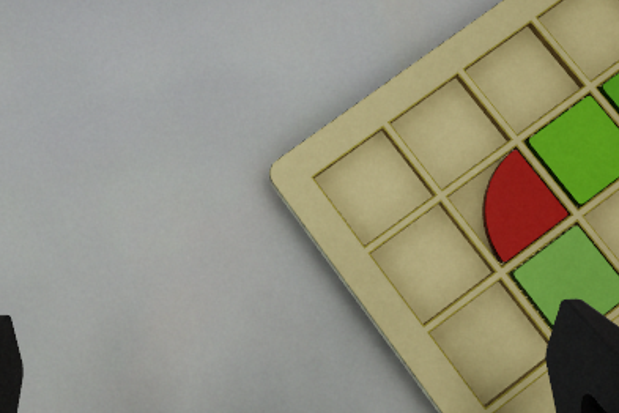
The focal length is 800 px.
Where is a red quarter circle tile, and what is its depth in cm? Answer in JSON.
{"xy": [533, 204], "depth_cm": 24.1}
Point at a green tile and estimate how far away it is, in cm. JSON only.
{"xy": [575, 152], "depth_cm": 24.4}
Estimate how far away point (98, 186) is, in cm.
25.3
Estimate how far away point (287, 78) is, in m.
0.259
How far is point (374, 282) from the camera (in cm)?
23.8
